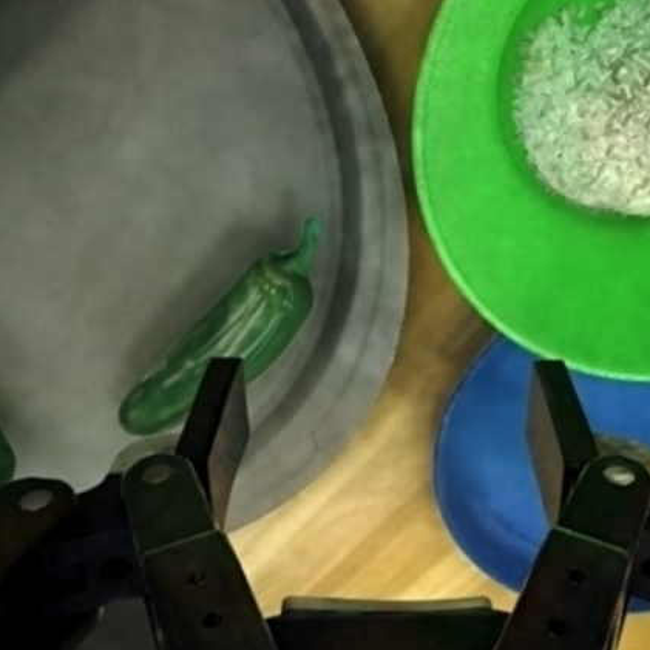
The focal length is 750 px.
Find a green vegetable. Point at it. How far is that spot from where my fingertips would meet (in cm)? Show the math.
Where the fingertips would meet: pixel (387, 381), depth ≈ 17.4 cm
Green vegetable: pixel (230, 325), depth ≈ 26.5 cm
Ahead = object depth - fingertip depth = 26.5 - 17.4 = 9.1 cm
Right of the fingertips ≈ -5.6 cm
Down from the fingertips ≈ -1.4 cm
Total distance = √(ahead² + right² + down²) = √(9.1² + (-5.6)² + (-1.4)²) = 10.8 cm
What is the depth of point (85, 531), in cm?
12.0
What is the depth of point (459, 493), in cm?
34.3
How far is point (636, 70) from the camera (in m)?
0.25
